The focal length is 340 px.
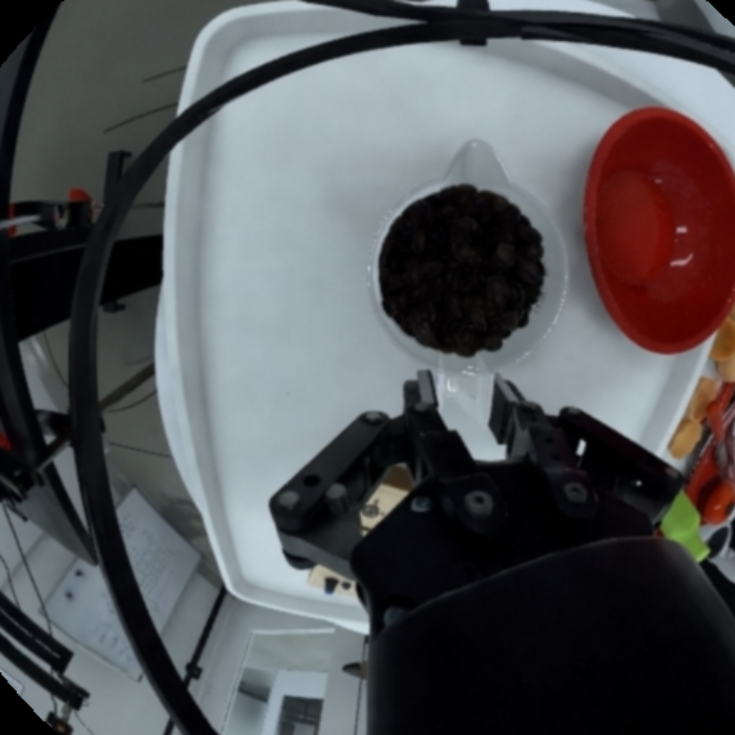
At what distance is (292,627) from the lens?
1.33 meters

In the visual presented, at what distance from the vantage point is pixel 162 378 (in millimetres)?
280

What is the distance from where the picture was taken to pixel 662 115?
0.10 metres

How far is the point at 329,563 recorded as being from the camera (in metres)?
0.08

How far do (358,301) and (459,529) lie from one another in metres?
0.18

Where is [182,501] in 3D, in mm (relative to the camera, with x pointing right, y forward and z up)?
(-946, 1447, -676)

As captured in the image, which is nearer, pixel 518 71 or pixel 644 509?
pixel 644 509

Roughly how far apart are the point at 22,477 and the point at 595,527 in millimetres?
366

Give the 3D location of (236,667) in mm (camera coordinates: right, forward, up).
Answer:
(-712, 1172, -1549)

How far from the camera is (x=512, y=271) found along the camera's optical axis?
5.51 inches

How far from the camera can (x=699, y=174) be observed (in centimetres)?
12.9

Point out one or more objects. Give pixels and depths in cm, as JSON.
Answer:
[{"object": "red bowl", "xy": [651, 259], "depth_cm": 18.4}, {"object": "clear measuring jug", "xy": [543, 315], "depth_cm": 13.4}]

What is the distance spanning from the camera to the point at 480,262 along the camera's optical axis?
0.460 ft

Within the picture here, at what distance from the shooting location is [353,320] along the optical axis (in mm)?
236

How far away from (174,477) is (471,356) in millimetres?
1652

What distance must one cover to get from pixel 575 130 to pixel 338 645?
173.9cm

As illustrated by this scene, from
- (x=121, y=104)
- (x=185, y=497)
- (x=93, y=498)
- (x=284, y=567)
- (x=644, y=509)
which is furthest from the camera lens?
(x=185, y=497)

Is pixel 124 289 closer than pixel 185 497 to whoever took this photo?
Yes
